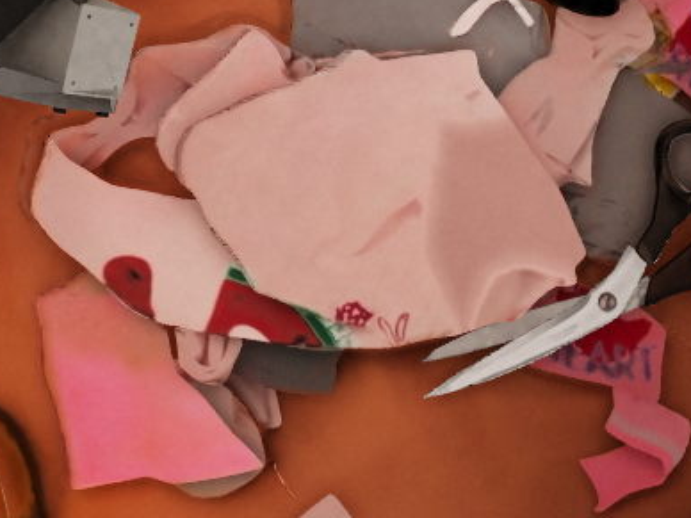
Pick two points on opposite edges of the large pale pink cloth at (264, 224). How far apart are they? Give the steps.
Actual size ≈ 23.2 cm
Opposite edges: (52, 239), (566, 204)
Size in the image = sqrt((566 - 52)^2 + (239 - 204)^2) = 515 px
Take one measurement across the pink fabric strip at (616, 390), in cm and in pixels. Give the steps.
Actual size ≈ 7.7 cm
Opposite edges: (591, 333), (659, 484)
Size in the image = sqrt((659 - 591)^2 + (484 - 333)^2) = 166 px
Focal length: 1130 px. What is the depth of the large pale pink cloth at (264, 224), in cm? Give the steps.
Distance = focal length * actual size / size in the image = 1130 * 23.2 / 515 = 50.9 cm
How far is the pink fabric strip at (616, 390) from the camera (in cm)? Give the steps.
Distance = focal length * actual size / size in the image = 1130 * 7.7 / 166 = 52.4 cm
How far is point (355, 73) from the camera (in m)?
0.522
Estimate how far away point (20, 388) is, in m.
0.501
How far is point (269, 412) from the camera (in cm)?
50.9
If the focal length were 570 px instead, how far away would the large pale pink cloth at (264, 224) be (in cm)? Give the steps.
Distance = focal length * actual size / size in the image = 570 * 23.2 / 515 = 25.7 cm
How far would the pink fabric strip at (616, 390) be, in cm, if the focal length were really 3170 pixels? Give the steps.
Distance = focal length * actual size / size in the image = 3170 * 7.7 / 166 = 147.0 cm
